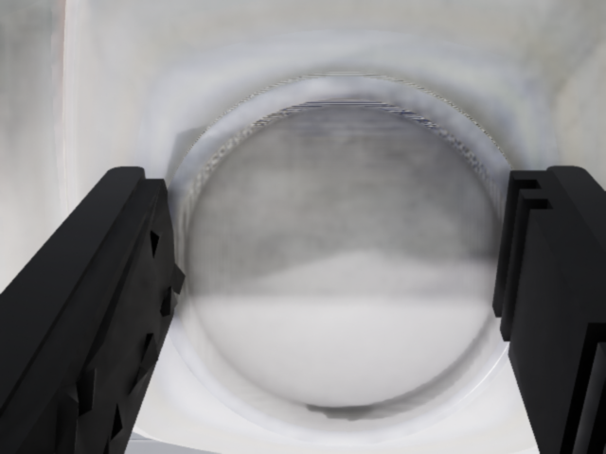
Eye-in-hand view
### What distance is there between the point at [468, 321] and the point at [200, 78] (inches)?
1.5 inches

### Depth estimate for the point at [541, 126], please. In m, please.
About 0.073 meters from the camera.

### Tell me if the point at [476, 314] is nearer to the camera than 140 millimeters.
yes

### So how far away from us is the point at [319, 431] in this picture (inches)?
The point at [319, 431] sits about 2.9 inches away.

